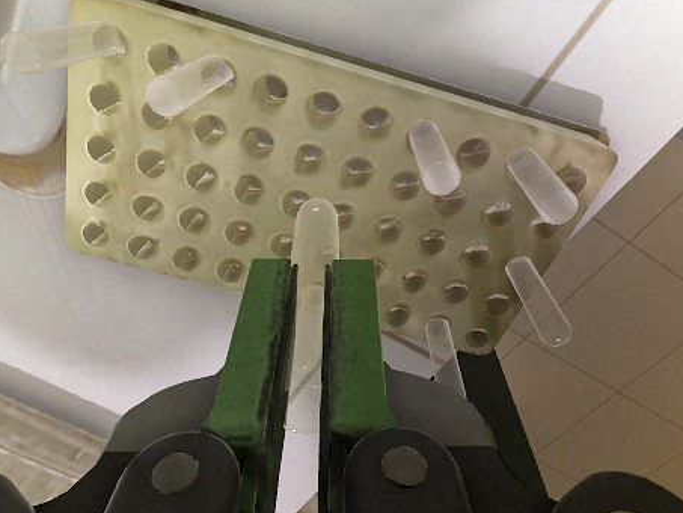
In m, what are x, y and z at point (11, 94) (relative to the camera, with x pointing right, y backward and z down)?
(-0.149, -0.209, -0.073)

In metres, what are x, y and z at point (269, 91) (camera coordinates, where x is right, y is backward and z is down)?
(-0.031, -0.202, -0.071)

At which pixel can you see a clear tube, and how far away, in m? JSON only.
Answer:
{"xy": [433, 157], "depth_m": 0.144}

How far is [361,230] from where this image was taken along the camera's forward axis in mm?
209

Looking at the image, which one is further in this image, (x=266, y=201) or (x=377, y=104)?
(x=266, y=201)

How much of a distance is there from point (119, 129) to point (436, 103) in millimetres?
128

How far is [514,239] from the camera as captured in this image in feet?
0.683

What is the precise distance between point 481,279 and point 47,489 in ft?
0.904

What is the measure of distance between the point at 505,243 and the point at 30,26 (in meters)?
0.223

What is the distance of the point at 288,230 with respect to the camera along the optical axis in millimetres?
211

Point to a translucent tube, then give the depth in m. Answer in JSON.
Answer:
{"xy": [210, 74], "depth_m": 0.158}

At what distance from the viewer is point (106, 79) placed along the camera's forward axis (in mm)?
182

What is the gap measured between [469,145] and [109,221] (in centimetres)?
16.6

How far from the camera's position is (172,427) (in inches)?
2.23

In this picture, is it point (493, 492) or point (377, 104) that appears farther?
point (377, 104)

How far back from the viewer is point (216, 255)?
0.718 ft

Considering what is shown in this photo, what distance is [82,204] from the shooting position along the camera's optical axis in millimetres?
209

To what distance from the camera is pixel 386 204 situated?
203mm

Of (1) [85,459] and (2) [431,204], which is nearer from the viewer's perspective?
(2) [431,204]
